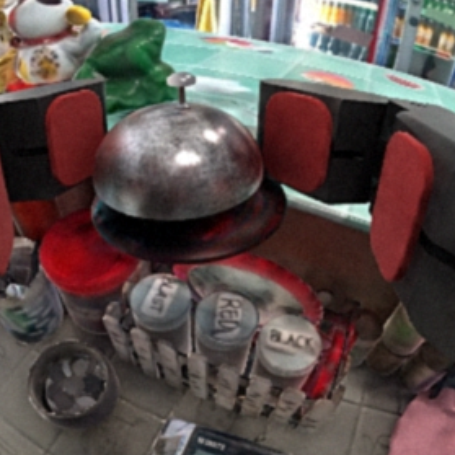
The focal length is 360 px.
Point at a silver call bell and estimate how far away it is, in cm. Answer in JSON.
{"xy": [149, 201], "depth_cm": 11.0}
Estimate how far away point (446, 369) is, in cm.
31.7
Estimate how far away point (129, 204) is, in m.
0.112
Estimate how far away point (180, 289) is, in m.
0.341
